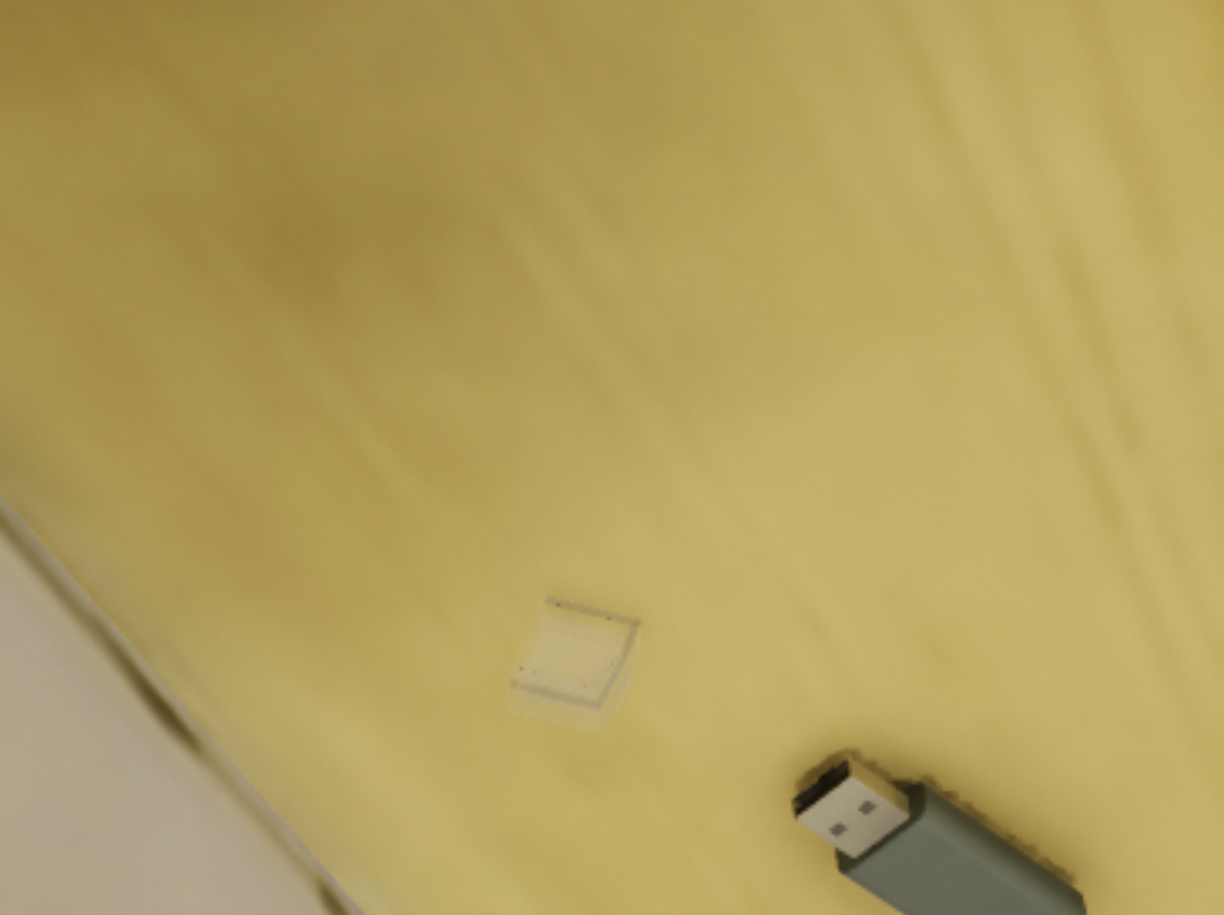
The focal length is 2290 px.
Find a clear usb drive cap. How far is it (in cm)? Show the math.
Pixel: (598, 658)
Opposite edges: (558, 723), (588, 606)
Size in pixels = sqrt((588 - 558)^2 + (723 - 606)^2) = 121 px
Actual size: about 1.8 cm
Distance from the camera = focal length * actual size / size in pixels = 2290 * 1.8 / 121 = 34.1 cm
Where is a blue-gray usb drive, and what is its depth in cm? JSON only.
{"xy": [920, 873], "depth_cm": 34.3}
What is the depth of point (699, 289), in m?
0.290
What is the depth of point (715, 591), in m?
0.321
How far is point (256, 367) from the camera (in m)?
0.296
